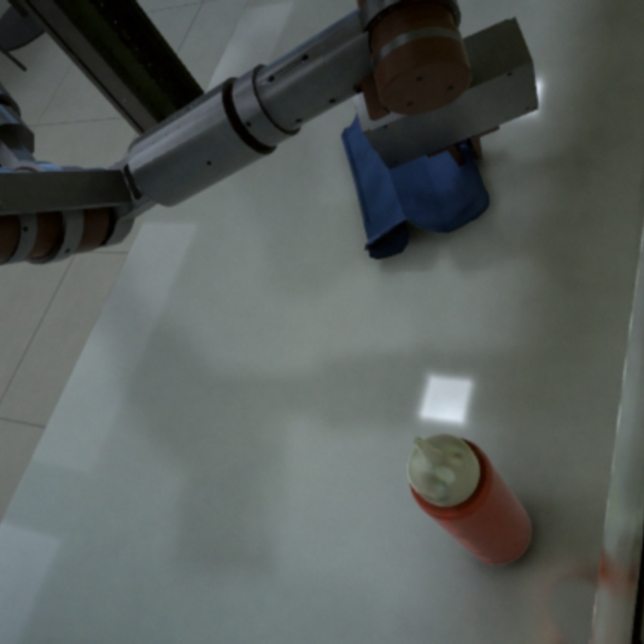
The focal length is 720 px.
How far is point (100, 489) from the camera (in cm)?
70.6
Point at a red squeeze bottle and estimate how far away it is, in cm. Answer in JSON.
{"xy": [492, 522], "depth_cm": 44.5}
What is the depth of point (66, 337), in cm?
222.0
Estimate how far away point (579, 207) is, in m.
0.65
